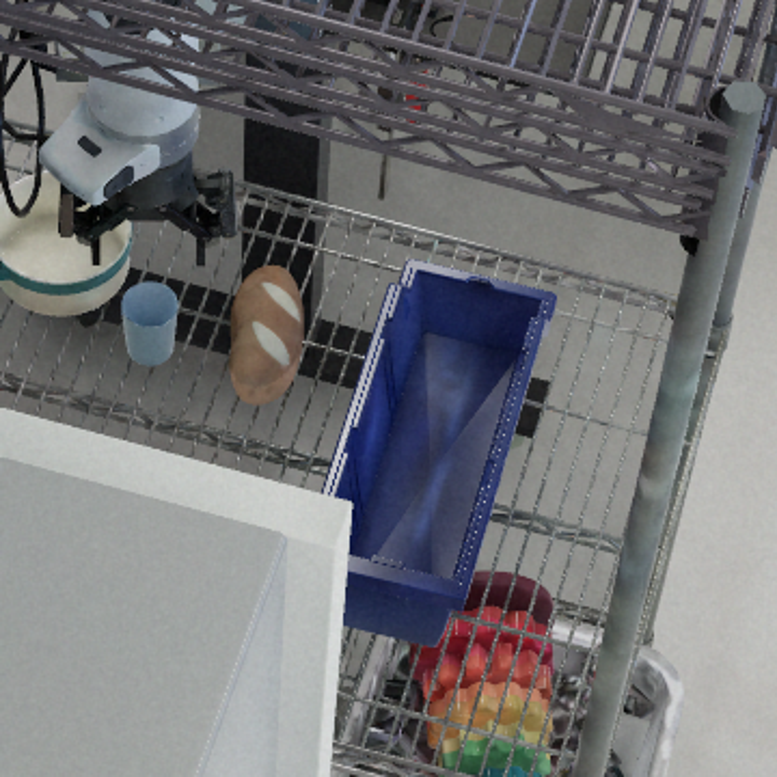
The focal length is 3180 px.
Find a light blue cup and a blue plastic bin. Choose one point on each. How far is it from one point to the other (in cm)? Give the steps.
Light blue cup: at (139, 301), depth ≈ 279.0 cm
Blue plastic bin: at (465, 421), depth ≈ 281.3 cm
Gap across the image ≈ 30.4 cm
Depth gap = 281.3 - 279.0 = 2.3 cm
Straight-line distance = √(gap across the image² + depth gap²) = √(30.4² + 2.3²) = 30.5 cm
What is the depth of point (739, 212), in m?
1.978
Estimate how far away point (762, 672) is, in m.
3.539
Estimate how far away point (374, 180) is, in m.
3.849
